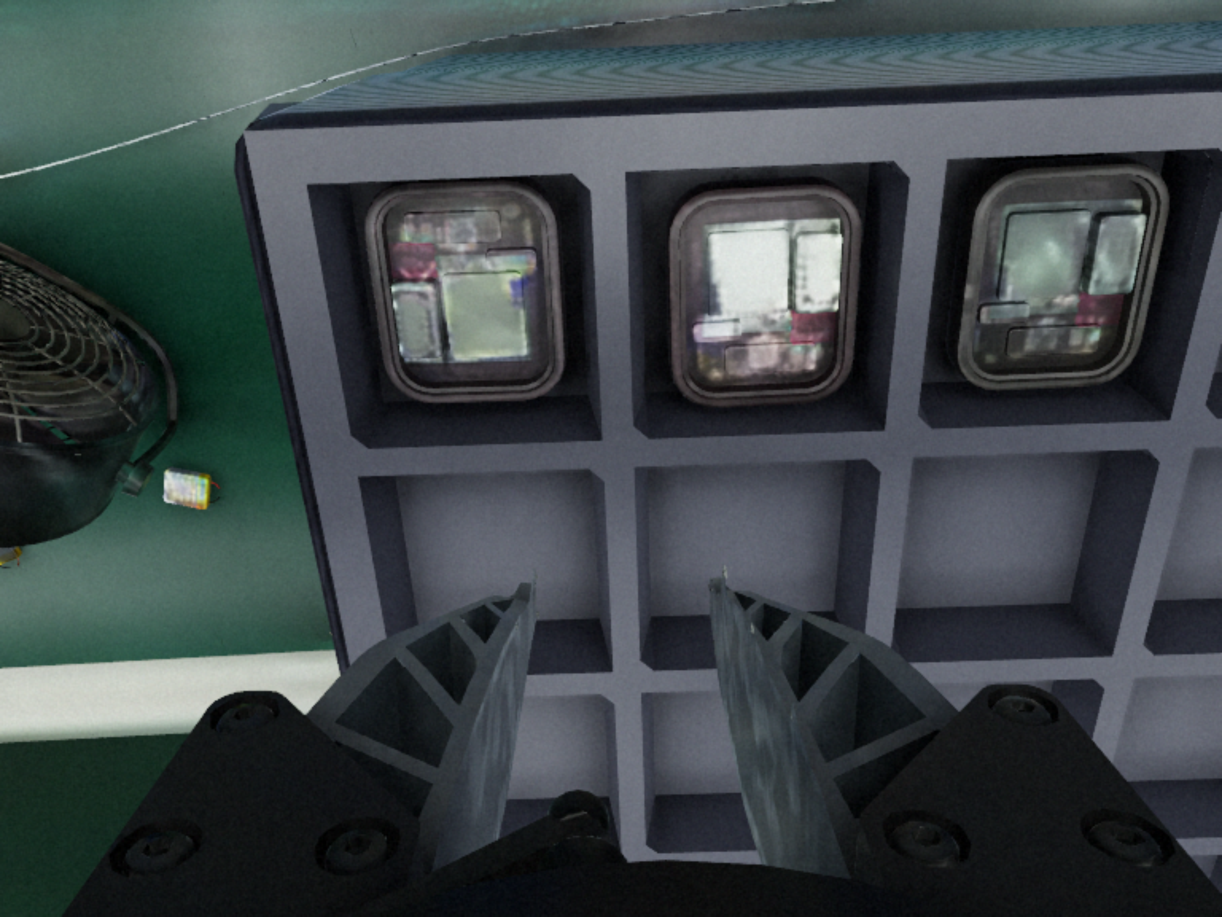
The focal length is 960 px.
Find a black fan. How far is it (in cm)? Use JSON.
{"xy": [75, 484], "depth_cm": 31.6}
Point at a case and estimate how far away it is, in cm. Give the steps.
Position in the image: (435, 250)
Edge pixels: (374, 295), (564, 285)
Apparent size = sqrt((564 - 374)^2 + (295 - 285)^2) = 190 px
Real size ≈ 3.6 cm
Distance = focal length * real size / apparent size = 960 * 3.6 / 190 = 18.2 cm
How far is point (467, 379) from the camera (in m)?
0.192
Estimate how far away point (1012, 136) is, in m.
0.162
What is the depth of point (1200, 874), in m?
0.068
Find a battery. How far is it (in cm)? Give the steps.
Position in the image: (194, 487)
Edge pixels: (163, 483), (209, 492)
Apparent size = sqrt((209 - 163)^2 + (492 - 483)^2) = 47 px
Real size ≈ 1.9 cm
Distance = focal length * real size / apparent size = 960 * 1.9 / 47 = 38.8 cm
